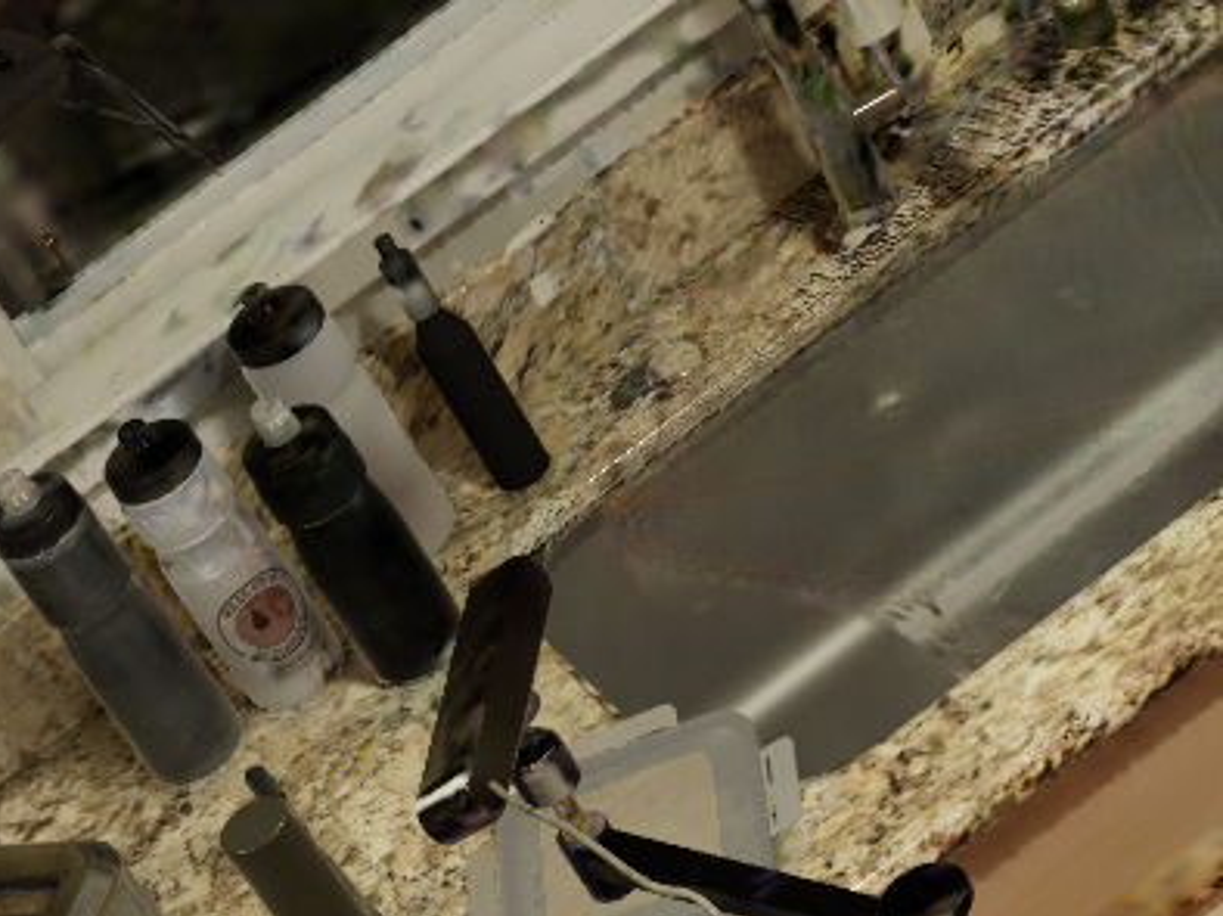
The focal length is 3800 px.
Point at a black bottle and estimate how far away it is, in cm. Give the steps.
Position in the image: (361, 585)
Opposite edges: (320, 595), (412, 534)
Size in pixels = sqrt((412 - 320)^2 + (595 - 534)^2) = 110 px
Physical size ≈ 7.3 cm
Distance = focal length * physical size / size in pixels = 3800 * 7.3 / 110 = 252.2 cm
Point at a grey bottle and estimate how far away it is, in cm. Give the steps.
Position in the image: (82, 585)
Opposite edges: (87, 682), (173, 621)
Size in pixels = sqrt((173 - 87)^2 + (682 - 621)^2) = 105 px
Physical size ≈ 7.0 cm
Distance = focal length * physical size / size in pixels = 3800 * 7.0 / 105 = 253.3 cm
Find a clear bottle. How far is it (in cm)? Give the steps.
Position in the image: (215, 541)
Opposite edges: (192, 616), (281, 555)
Size in pixels = sqrt((281 - 192)^2 + (616 - 555)^2) = 108 px
Physical size ≈ 7.2 cm
Distance = focal length * physical size / size in pixels = 3800 * 7.2 / 108 = 253.3 cm
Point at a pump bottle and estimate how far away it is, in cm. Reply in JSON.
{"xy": [451, 361], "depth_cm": 257.2}
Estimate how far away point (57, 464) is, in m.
2.608
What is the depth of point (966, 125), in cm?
269.4
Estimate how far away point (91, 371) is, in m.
2.649
